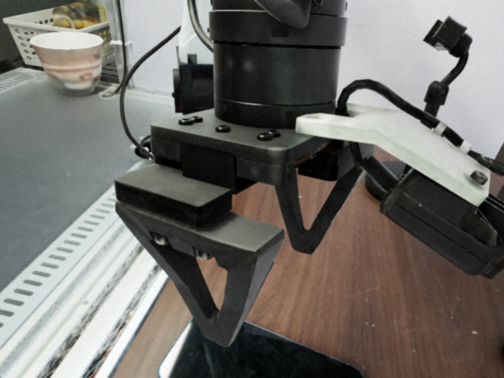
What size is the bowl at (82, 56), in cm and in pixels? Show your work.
Real size ≈ 11.9 cm
Edge pixels: (63, 93), (67, 31)
Size in the image = sqrt((67 - 63)^2 + (93 - 31)^2) = 62 px
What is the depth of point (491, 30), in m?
0.59
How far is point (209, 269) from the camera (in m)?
0.38
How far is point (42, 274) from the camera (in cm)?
35.0
